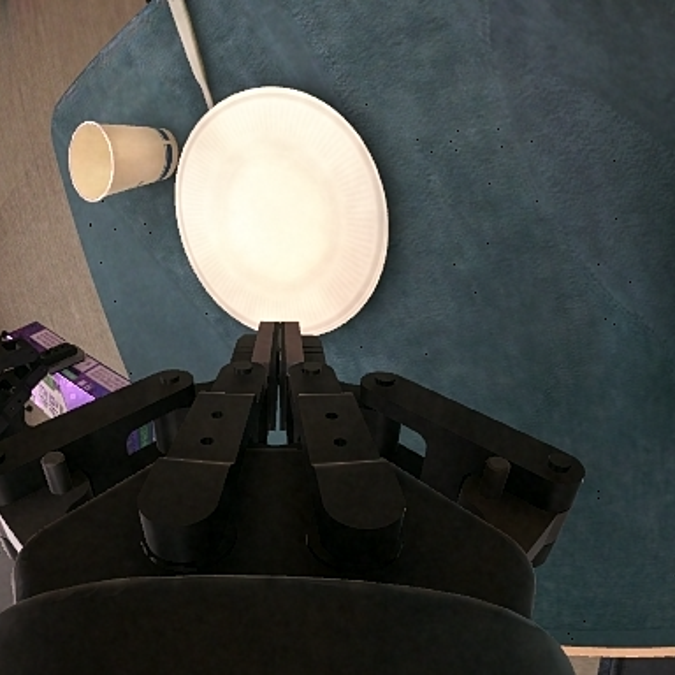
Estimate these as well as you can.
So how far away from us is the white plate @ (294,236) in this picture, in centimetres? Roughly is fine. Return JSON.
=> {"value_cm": 36}
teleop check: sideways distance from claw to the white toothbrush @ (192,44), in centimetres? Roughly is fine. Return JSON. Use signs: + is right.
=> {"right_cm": -8}
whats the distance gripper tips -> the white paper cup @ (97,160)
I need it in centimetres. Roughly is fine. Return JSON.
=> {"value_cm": 35}
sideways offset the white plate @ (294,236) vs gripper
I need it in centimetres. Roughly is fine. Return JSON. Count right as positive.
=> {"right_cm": 1}
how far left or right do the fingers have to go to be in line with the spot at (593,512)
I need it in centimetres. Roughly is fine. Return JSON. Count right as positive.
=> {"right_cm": 24}
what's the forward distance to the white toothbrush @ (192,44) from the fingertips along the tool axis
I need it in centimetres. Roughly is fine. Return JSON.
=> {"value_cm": 27}
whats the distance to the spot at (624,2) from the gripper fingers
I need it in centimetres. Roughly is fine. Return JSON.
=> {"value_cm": 29}
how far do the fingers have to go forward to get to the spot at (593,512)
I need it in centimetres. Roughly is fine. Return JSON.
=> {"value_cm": 7}
